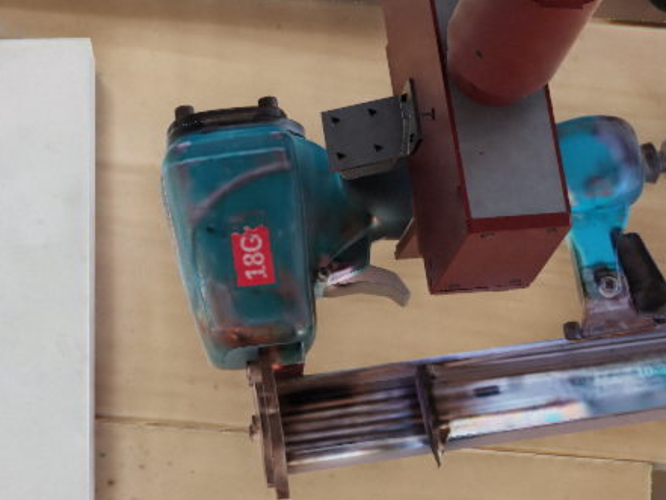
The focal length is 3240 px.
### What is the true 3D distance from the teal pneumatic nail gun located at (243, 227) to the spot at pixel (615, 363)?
0.17 m.

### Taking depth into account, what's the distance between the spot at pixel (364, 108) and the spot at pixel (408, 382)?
0.13 m.

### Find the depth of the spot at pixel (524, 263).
1.31 m.

